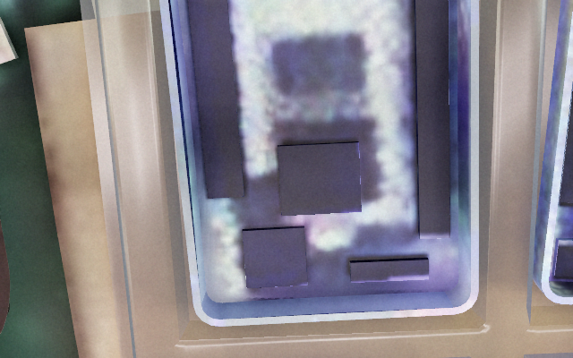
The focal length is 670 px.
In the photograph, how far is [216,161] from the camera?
0.492 feet

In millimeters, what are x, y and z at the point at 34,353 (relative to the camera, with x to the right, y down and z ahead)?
(-69, 48, 185)

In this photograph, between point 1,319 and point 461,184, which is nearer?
point 1,319

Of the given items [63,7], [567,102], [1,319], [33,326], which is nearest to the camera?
[1,319]

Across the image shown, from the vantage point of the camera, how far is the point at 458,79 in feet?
0.48

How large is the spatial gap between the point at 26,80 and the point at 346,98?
0.261 feet

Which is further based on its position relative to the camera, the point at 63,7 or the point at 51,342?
the point at 51,342

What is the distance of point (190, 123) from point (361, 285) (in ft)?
0.18

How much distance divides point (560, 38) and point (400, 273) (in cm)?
6.2

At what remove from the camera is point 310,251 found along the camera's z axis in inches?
6.18

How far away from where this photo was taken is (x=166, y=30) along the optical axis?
13.6 cm

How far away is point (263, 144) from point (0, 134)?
0.07m

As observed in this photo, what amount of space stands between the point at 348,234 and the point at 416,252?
0.02m

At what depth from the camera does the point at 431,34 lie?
0.469 ft

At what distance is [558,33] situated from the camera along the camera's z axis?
14.3cm

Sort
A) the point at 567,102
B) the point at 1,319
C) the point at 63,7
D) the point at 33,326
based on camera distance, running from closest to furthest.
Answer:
the point at 1,319 < the point at 567,102 < the point at 63,7 < the point at 33,326

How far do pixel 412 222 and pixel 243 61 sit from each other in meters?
0.05

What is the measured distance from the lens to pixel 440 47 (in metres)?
0.14

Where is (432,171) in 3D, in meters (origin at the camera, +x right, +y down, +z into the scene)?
(0.033, -0.002, 0.151)

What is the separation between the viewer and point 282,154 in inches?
5.89

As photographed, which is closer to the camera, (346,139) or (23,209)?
(346,139)

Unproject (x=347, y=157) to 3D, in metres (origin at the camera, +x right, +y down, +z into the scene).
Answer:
(0.014, -0.005, 0.150)

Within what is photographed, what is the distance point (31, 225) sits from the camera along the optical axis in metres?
0.18
